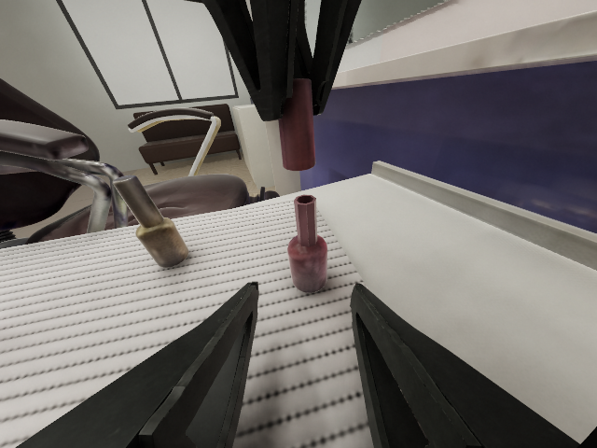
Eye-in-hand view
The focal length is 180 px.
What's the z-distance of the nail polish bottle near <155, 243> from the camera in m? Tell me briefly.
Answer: 0.146 m.
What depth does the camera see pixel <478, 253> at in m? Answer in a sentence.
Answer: That's 0.154 m.
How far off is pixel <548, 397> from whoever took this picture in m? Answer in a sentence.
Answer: I'd say 0.083 m.
